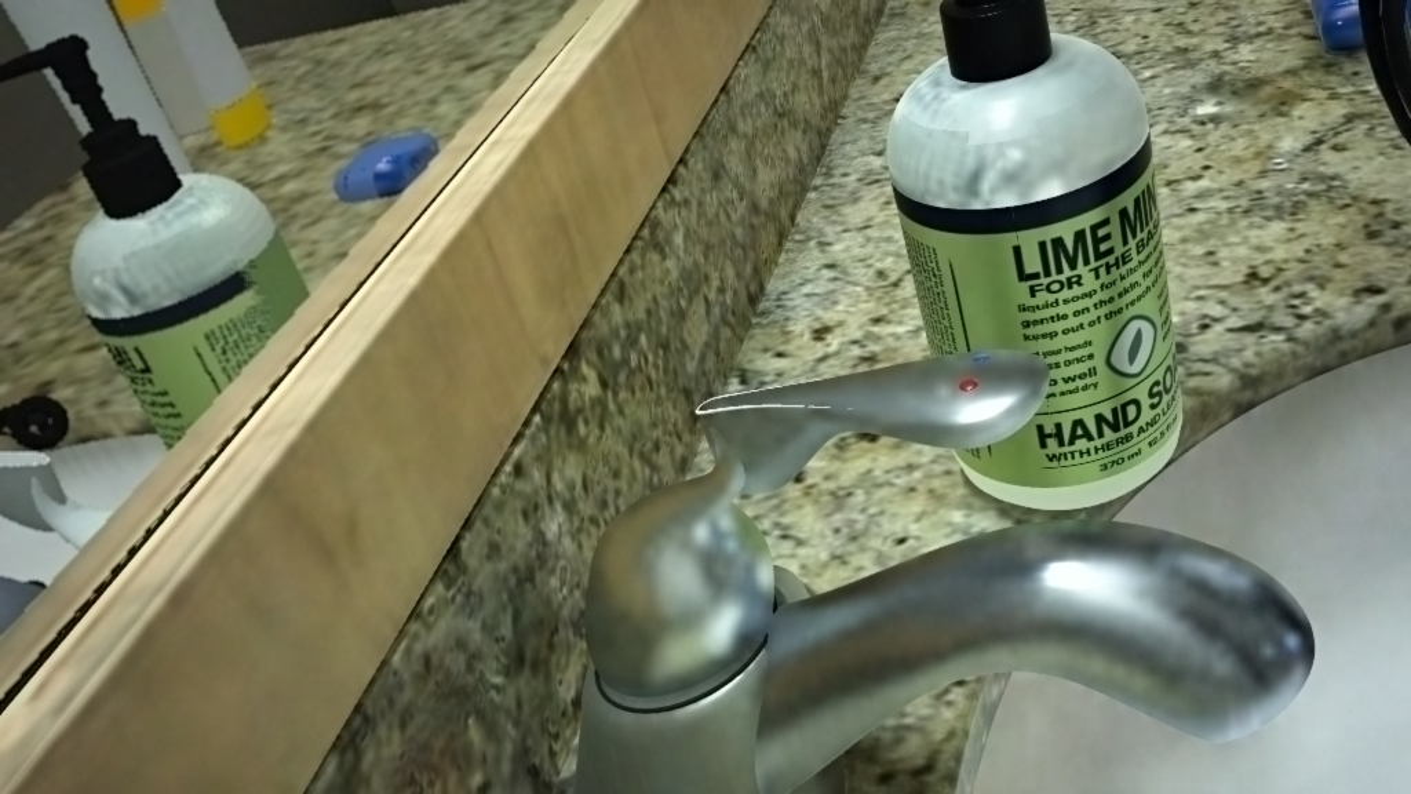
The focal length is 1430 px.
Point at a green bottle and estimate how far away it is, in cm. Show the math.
Location: (1058, 266)
Opposite edges: (919, 302), (1164, 250)
Apparent size = √((1164 − 919)² + (302 − 250)²) = 250 px
True size ≈ 6.5 cm
Distance = focal length × true size ÷ apparent size = 1430 × 6.5 ÷ 250 = 37.2 cm
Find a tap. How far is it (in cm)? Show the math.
Location: (1007, 590)
Opposite edges: (581, 706), (1302, 609)
Apparent size = √((1302 − 581)² + (706 − 609)²) = 727 px
True size ≈ 15.2 cm
Distance = focal length × true size ÷ apparent size = 1430 × 15.2 ÷ 727 = 29.9 cm
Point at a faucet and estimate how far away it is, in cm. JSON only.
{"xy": [706, 590], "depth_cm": 30.1}
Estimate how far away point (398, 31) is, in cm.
36.2
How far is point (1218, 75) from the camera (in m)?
0.617
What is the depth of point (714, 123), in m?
0.530
